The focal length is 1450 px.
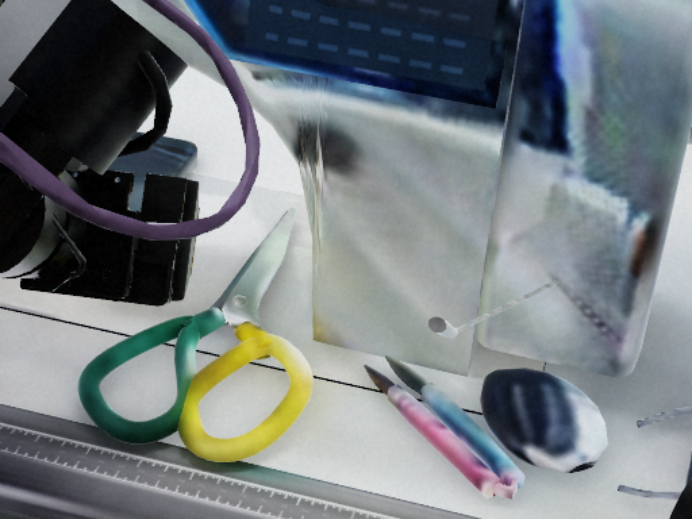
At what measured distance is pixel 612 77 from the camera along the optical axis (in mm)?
661

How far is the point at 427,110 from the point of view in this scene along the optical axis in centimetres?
68.7

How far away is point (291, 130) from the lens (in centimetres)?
71.6

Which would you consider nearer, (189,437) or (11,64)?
(11,64)

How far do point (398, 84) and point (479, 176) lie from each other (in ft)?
0.195

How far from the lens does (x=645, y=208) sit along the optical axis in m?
0.689

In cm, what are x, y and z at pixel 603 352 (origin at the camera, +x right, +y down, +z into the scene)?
(13.1, 4.7, 73.4)

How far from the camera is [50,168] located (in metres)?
0.572

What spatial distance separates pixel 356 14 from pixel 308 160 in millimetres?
83

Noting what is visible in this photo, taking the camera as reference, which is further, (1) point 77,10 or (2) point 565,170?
(2) point 565,170

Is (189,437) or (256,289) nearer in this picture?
(189,437)

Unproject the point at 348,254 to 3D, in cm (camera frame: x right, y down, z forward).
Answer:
(0.1, -0.2, 74.6)

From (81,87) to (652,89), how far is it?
259 mm

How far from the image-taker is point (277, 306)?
0.806 metres

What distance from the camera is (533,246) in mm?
714

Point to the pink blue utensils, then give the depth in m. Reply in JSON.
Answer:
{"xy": [489, 468], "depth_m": 0.696}

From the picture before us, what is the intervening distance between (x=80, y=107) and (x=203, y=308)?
0.799 feet

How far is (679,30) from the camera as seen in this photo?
0.642m
